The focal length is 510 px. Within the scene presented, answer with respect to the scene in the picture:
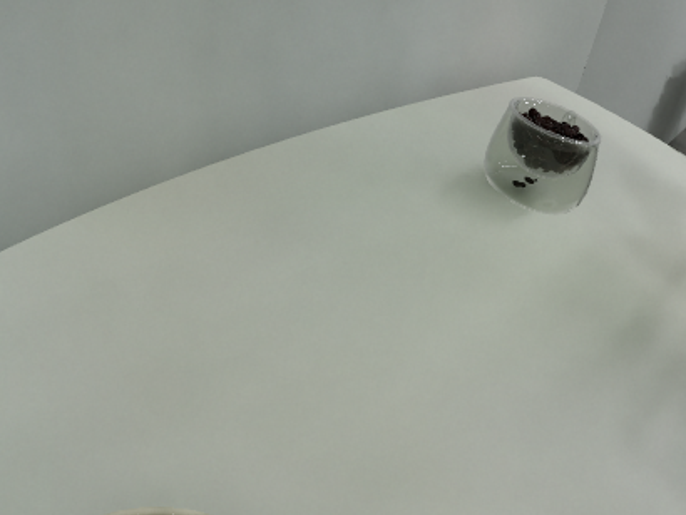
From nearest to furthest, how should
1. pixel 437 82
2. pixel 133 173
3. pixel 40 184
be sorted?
pixel 40 184
pixel 133 173
pixel 437 82

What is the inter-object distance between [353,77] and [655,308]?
38.0 cm

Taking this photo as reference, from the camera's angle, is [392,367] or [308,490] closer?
[308,490]

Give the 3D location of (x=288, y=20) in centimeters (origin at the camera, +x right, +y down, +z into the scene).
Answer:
(-4.8, -21.6, 43.2)

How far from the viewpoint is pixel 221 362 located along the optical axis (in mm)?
279

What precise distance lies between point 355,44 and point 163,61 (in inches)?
8.68

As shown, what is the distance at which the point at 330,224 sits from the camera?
391mm

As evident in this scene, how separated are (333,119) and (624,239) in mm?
330

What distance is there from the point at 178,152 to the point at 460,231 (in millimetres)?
251

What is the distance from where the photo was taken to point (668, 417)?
286 mm

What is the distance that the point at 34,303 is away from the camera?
0.953 ft

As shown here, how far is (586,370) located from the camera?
31.0 centimetres

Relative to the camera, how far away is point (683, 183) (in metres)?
0.597

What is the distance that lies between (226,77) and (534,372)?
34.0 centimetres

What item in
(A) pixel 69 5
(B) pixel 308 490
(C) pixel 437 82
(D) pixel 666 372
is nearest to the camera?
(B) pixel 308 490

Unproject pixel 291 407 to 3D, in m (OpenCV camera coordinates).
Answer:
(-0.027, 0.079, 0.262)

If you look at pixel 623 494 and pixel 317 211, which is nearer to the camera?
pixel 623 494

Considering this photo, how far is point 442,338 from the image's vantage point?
0.315 meters

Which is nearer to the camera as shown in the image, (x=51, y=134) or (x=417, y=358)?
(x=417, y=358)

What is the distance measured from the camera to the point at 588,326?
343mm

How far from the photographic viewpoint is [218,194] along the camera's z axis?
1.326 ft

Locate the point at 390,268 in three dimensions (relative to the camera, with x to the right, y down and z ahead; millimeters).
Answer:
(34, 8, 361)

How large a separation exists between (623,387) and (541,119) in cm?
26.2
